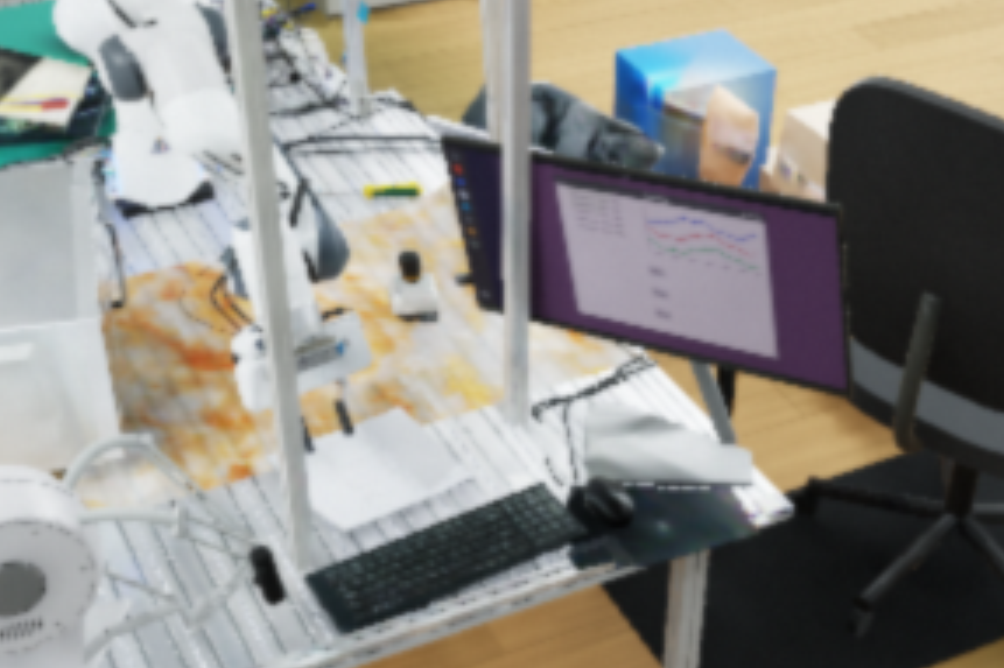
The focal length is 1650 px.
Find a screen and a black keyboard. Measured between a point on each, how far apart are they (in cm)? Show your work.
Screen: at (746, 257), depth ≈ 211.2 cm
Black keyboard: at (390, 592), depth ≈ 217.1 cm
Offset across the image ≈ 63.5 cm
Depth offset = 217.1 - 211.2 = 5.9 cm
Straight-line distance = √(offset across the image² + depth offset²) = √(63.5² + 5.9²) = 63.8 cm
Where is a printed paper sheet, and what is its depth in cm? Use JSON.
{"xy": [386, 470], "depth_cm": 239.3}
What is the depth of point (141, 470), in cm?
238.5
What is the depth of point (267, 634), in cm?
213.1
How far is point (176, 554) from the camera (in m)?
2.248
